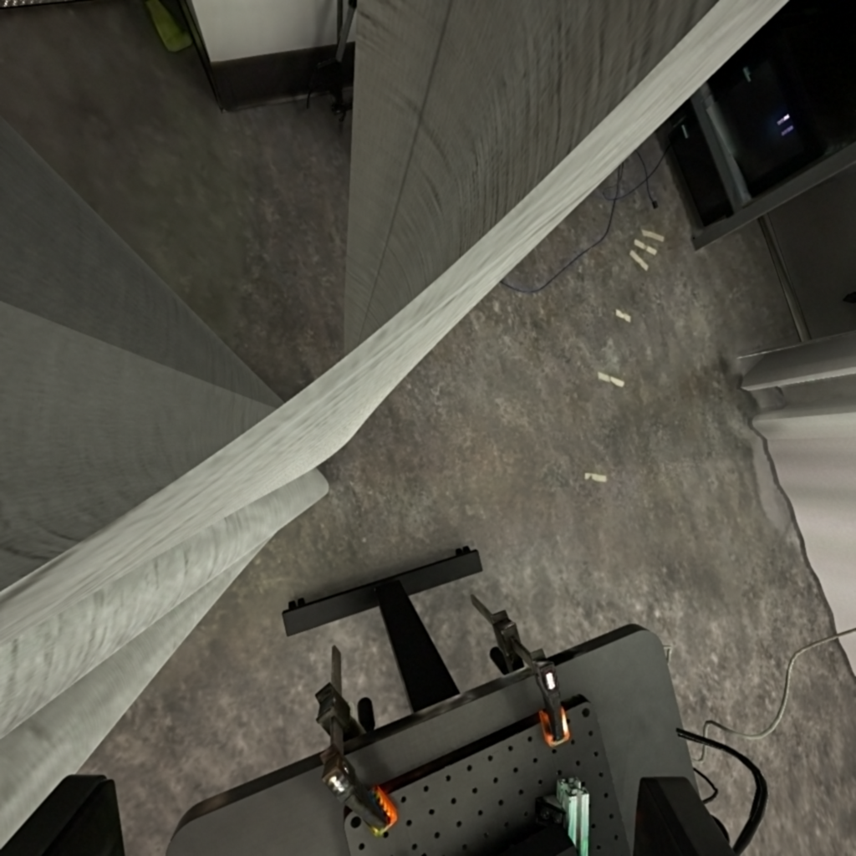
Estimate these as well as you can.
In the wrist camera view, aligning the jaws with the spot at 213,410 takes a move of 10 cm left and 5 cm up.
The spot at 478,121 lies roughly 15 cm from the fingertips.
The spot at 4,440 sits 10 cm from the gripper's fingertips.
The approach-axis offset between the TCP and the spot at 213,410 is 13 cm.
